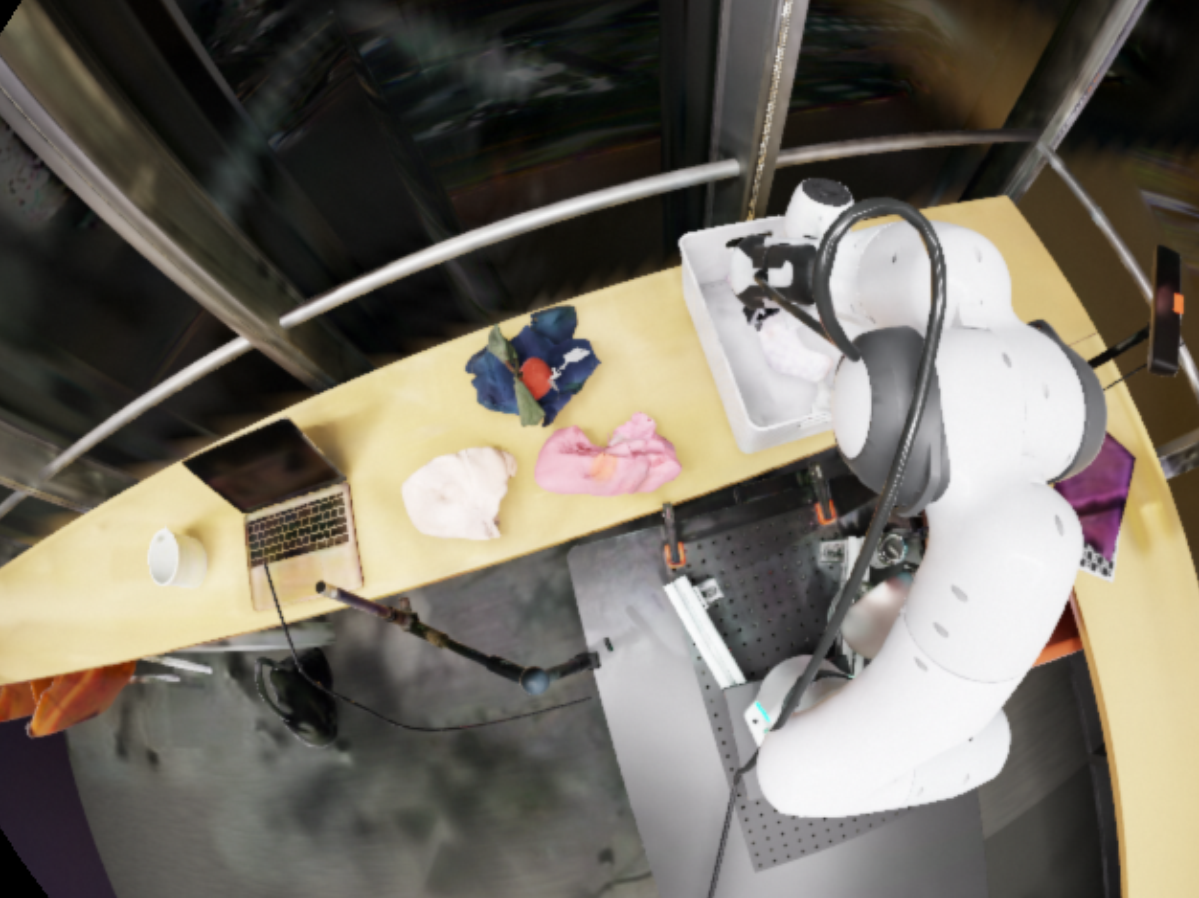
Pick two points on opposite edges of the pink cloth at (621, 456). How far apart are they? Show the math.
Real span ~ 23.8 cm
Edges: (534, 475), (673, 445)
Span in the image = sqrt((673 - 534)**2 + (475 - 445)**2) = 142 px
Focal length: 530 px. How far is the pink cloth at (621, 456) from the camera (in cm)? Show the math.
Depth = focal length * real span / span in the image = 530 * 23.8 / 142 = 88.8 cm
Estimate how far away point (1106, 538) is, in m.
0.83
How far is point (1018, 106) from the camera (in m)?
1.03
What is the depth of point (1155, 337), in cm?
38.1
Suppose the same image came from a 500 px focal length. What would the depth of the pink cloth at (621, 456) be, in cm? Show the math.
Depth = focal length * real span / span in the image = 500 * 23.8 / 142 = 83.8 cm
